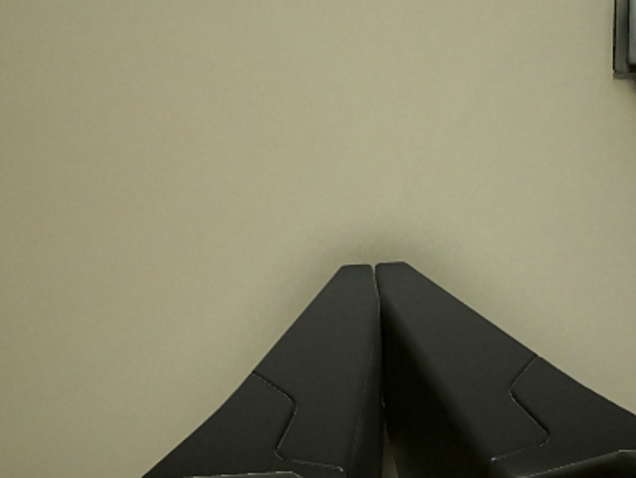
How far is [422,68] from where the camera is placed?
0.338 ft

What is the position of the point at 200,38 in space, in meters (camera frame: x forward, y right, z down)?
(0.100, -0.014, -0.023)

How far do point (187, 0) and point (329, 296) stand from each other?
1.49 inches

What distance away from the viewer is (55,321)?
0.11 m

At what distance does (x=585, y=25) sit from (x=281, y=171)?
4.1 centimetres

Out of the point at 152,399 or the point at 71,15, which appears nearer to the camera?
the point at 71,15

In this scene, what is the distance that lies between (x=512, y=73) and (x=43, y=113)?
57 millimetres

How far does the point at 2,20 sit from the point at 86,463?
6.2 cm

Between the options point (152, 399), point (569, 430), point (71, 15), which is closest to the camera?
point (569, 430)

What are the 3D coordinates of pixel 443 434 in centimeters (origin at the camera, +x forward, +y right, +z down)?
(7.5, 1.1, 1.7)

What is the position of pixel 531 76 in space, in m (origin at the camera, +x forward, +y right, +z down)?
(0.104, 0.026, -0.020)

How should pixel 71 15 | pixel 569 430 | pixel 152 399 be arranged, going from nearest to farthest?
pixel 569 430 → pixel 71 15 → pixel 152 399

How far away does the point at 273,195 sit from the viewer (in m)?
0.11

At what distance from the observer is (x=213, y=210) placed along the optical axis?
0.356 feet

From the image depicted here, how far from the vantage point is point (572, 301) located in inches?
4.62

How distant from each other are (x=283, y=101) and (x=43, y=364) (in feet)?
0.16

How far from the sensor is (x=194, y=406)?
0.12 meters

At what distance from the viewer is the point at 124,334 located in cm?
11.5

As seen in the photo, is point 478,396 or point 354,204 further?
point 354,204

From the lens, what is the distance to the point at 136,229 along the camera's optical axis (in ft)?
0.36

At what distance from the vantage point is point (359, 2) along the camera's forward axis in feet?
0.33

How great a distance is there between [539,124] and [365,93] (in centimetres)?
2.3

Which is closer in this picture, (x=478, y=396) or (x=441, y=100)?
(x=478, y=396)
